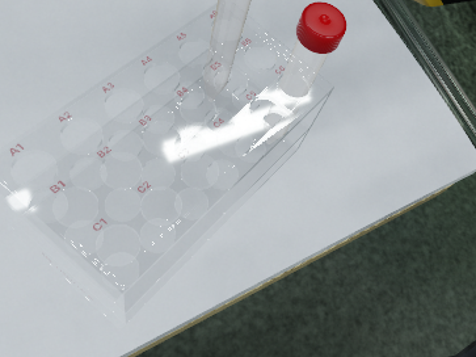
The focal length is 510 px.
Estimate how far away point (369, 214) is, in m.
0.330
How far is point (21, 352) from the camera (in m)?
0.240
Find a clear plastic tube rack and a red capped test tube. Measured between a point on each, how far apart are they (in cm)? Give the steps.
Clear plastic tube rack: pixel (133, 205), depth ≈ 21.4 cm
Red capped test tube: pixel (228, 9), depth ≈ 25.2 cm
Difference in the image plane ≈ 10.0 cm
Depth difference = 25.2 - 21.4 = 3.8 cm
Total distance = √(difference in the image plane² + depth difference²) = √(10.0² + 3.8²) = 10.7 cm
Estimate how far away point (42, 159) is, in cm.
28.3
